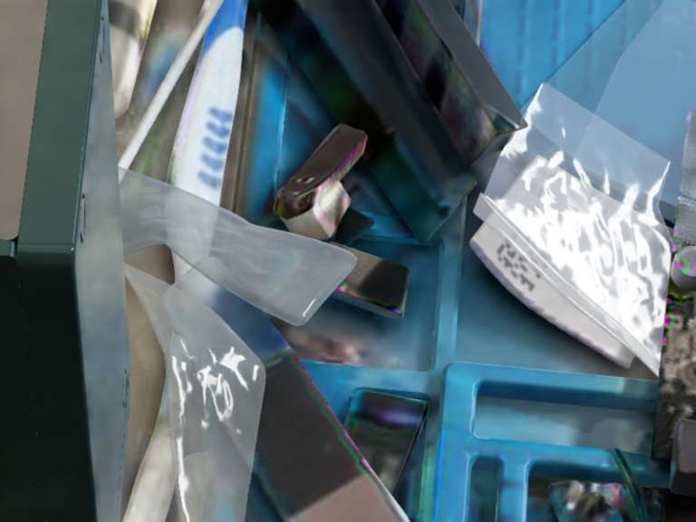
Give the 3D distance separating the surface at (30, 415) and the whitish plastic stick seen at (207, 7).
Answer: Around 11.5 inches, point to point.
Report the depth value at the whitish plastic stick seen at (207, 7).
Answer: Maybe 21.8 inches.
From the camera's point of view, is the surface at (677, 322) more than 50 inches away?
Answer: No
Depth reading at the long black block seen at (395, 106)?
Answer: Maybe 21.4 inches.
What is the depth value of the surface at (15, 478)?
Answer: Approximately 11.2 inches.
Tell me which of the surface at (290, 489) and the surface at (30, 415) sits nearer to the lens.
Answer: The surface at (30, 415).
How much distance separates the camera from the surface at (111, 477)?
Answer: 12.2 inches, roughly.
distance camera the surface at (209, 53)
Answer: Close to 21.7 inches.
